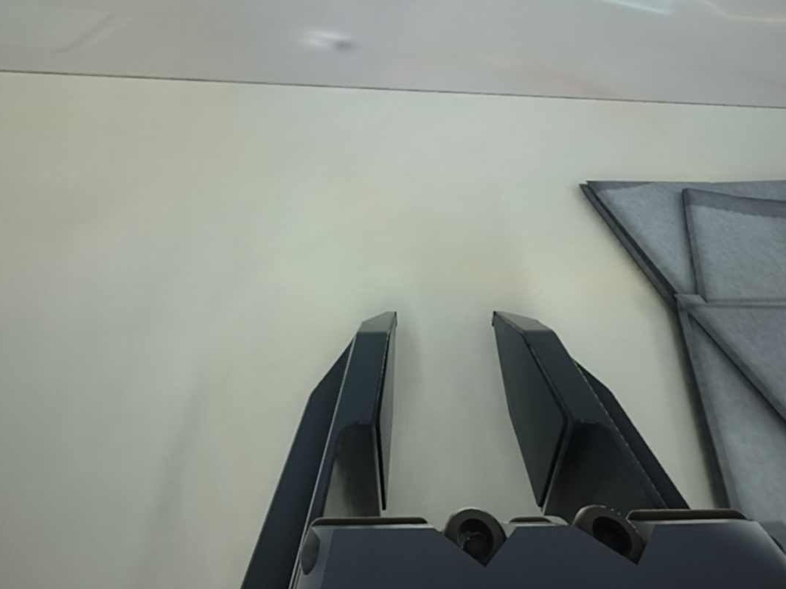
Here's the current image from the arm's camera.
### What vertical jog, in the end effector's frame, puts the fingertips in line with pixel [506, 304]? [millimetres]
In the end effector's frame, the vertical correction needed to align with pixel [506, 304] is 20 millimetres down.

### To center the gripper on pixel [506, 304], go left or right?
For alignment with pixel [506, 304], the direction of travel is right.

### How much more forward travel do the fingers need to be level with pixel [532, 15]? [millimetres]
The axial distance from the jaws to pixel [532, 15] is 303 millimetres.

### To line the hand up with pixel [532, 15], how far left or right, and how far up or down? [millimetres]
You point straight at pixel [532, 15] after moving 99 millimetres to the right and 128 millimetres up.

